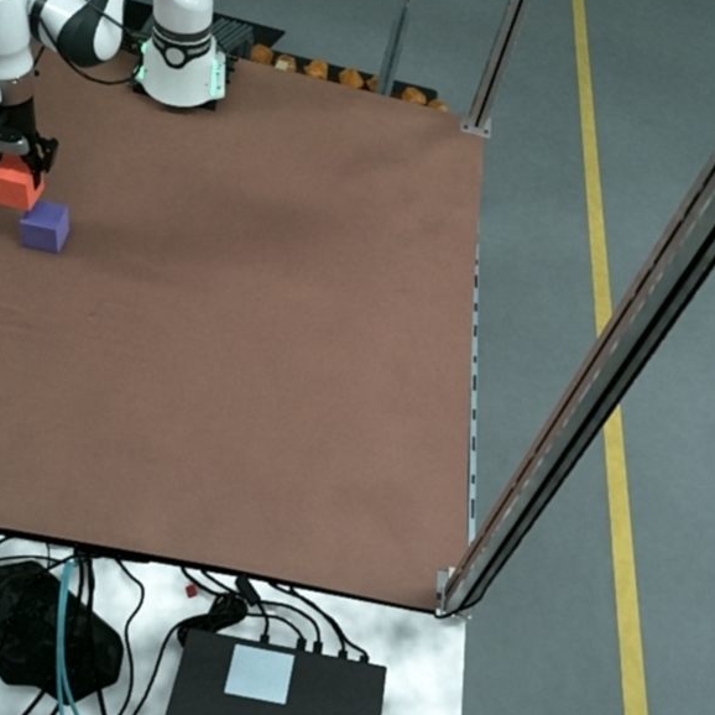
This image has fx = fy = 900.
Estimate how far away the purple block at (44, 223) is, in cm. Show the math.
Actual span ≈ 8.6 cm
Endpoints: (39, 250), (49, 201)
Apparent span = √((49 - 39)² + (250 - 201)²) = 50 px
Depth = focal length · actual span / apparent span = 900 · 8.6 / 50 = 154.8 cm
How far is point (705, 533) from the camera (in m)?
2.405
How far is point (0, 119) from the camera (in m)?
1.313
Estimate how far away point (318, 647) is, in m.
1.176
